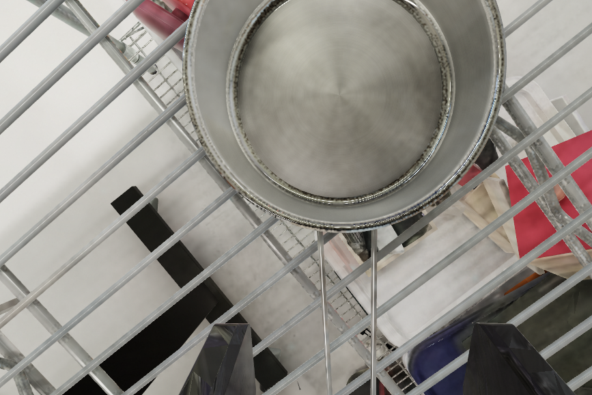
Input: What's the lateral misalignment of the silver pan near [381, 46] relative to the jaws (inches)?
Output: 0.5 right
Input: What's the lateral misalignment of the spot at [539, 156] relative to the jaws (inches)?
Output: 3.3 right
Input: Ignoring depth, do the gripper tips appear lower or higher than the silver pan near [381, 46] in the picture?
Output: lower
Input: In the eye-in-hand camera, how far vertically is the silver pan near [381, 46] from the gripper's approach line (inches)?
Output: 3.0 up
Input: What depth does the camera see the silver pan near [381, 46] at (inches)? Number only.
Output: 4.8
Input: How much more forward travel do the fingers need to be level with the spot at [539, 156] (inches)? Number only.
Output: 2.9
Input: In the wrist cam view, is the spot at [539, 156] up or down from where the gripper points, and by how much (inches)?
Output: 1.4 up
